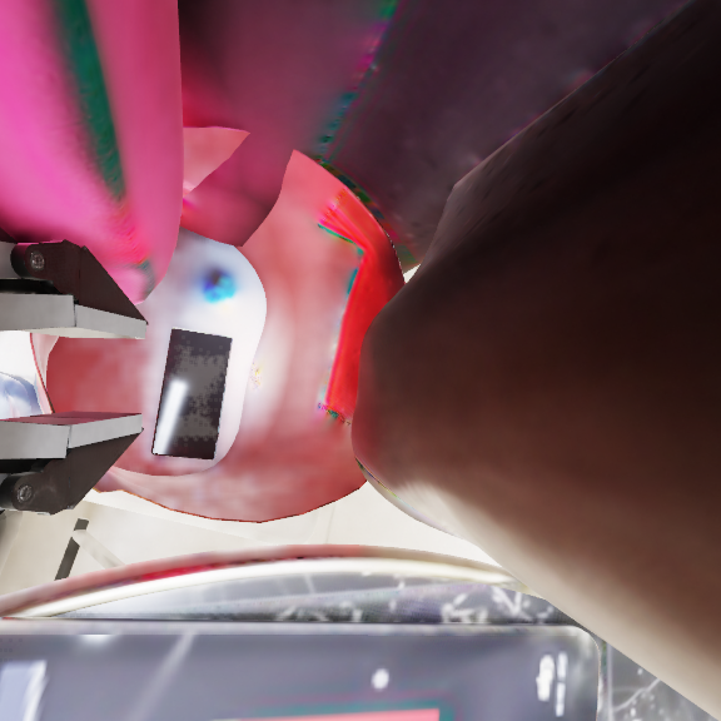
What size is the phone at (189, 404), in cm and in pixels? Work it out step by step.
Physical size ~ 13.7 cm
Endpoints: (182, 457), (201, 331)
Apparent size = sqrt((201 - 182)**2 + (457 - 331)**2) = 127 px
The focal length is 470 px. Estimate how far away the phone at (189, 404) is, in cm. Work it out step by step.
Depth = focal length * physical size / apparent size = 470 * 13.7 / 127 = 50.7 cm
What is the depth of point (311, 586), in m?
0.176
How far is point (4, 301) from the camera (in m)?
0.100
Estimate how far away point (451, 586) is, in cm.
19.4
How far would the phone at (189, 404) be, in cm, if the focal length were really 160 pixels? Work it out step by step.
Depth = focal length * physical size / apparent size = 160 * 13.7 / 127 = 17.3 cm
